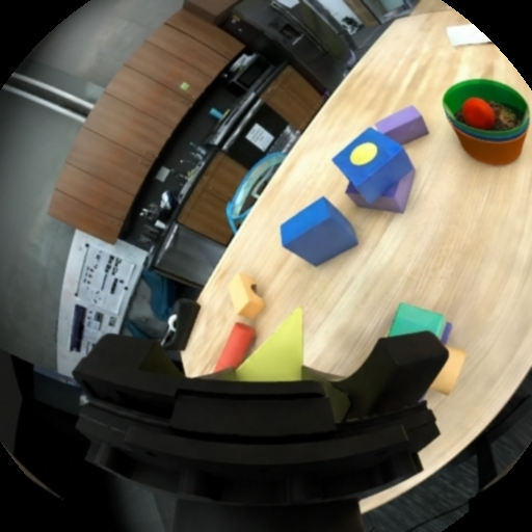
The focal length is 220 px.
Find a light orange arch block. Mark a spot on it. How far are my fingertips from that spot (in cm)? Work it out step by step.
Where the fingertips would meet: at (266, 370), depth ≈ 14.9 cm
Light orange arch block: at (241, 301), depth ≈ 36.4 cm
Ahead = object depth - fingertip depth = 36.4 - 14.9 = 21.5 cm
Right of the fingertips ≈ -4.1 cm
Down from the fingertips ≈ -1.7 cm
Total distance = √(ahead² + right² + down²) = √(21.5² + (-4.1)² + (-1.7)²) = 22.0 cm
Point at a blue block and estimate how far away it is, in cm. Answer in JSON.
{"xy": [384, 174], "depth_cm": 20.8}
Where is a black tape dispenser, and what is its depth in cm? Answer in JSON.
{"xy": [178, 321], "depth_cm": 53.0}
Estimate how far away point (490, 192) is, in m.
0.146
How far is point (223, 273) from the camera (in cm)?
53.3
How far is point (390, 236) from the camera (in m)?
0.245
